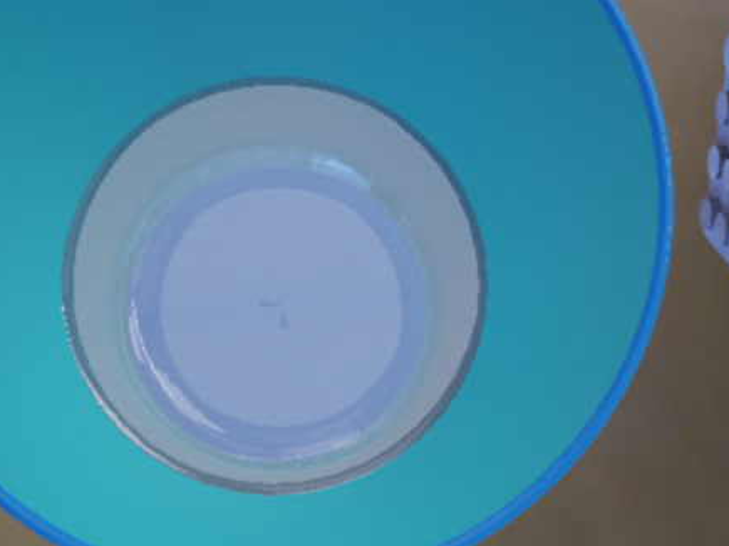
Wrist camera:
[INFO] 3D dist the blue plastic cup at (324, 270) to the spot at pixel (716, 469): 76 mm.
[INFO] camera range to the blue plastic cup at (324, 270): 166 mm.
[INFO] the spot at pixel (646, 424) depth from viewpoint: 195 mm.
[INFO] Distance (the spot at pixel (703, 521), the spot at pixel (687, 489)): 5 mm.
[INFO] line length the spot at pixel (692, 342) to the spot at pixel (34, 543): 111 mm.
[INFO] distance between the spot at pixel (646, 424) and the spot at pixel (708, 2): 75 mm.
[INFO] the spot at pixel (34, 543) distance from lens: 186 mm.
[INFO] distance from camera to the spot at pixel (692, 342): 198 mm.
